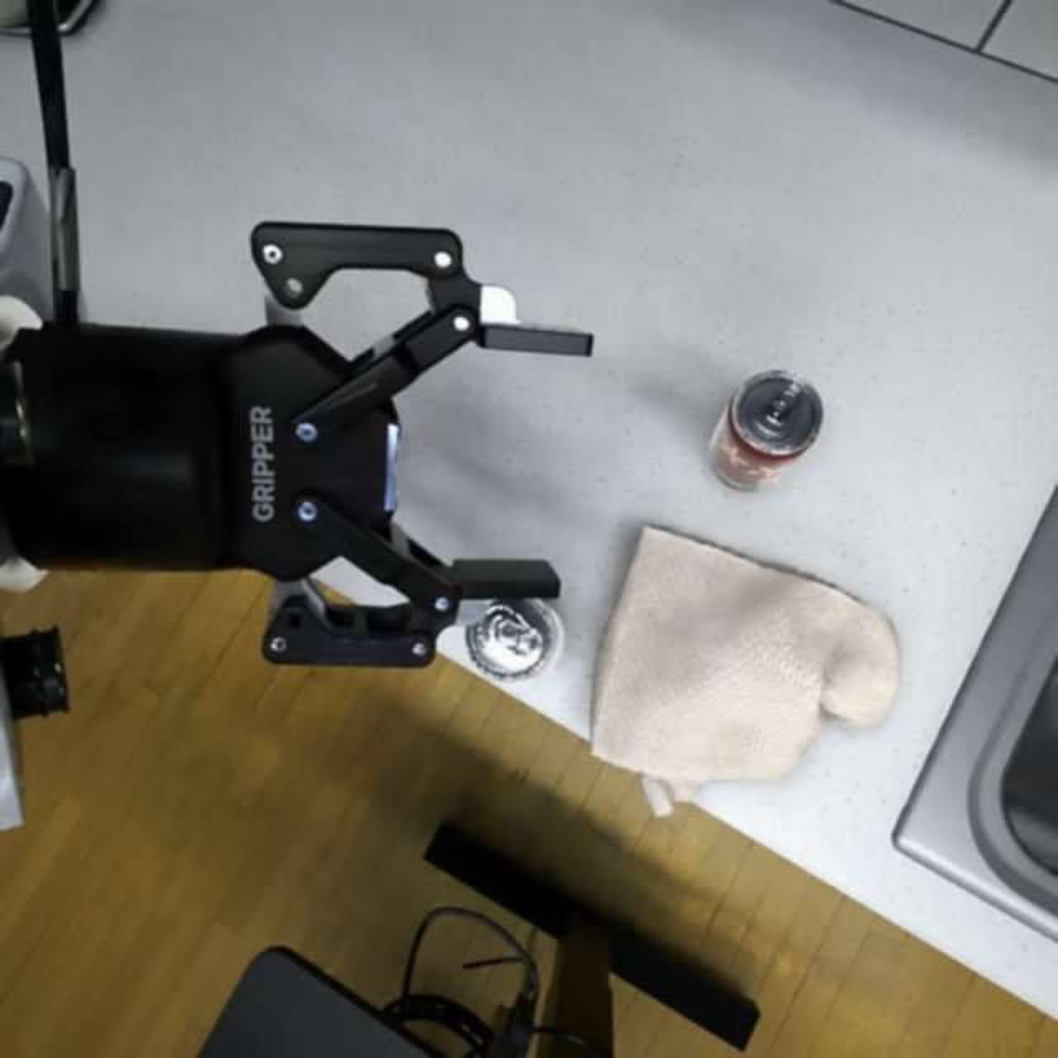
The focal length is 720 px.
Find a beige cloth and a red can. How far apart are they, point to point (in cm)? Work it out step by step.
Beige cloth: at (736, 698), depth: about 45.9 cm
Red can: at (769, 405), depth: about 44.3 cm
Gap across the image: about 18.4 cm
Depth gap = 45.9 - 44.3 = 1.6 cm
Straight-line distance = sqrt(gap across the image^2 + depth gap^2) = sqrt(18.4^2 + 1.6^2) = 18.5 cm
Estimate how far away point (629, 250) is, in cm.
58.3
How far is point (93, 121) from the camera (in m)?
0.659
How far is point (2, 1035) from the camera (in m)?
1.365
